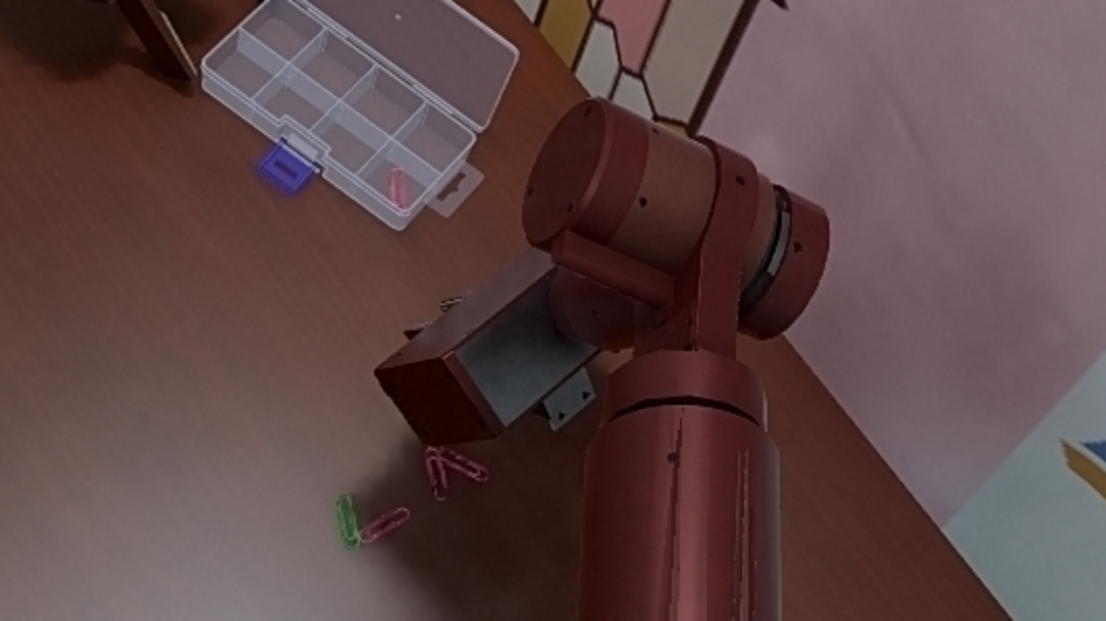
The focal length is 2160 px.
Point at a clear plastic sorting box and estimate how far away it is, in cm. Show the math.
Location: (385, 11)
Edge pixels: (251, 13), (482, 178)
Span in the image = sqrt((482 - 251)^2 + (178 - 13)^2) = 284 px
Actual span ≈ 15.4 cm
Distance from the camera = focal length * actual span / span in the image = 2160 * 15.4 / 284 = 117.1 cm
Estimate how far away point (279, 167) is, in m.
1.12
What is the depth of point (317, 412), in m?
1.06
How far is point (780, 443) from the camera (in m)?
1.12
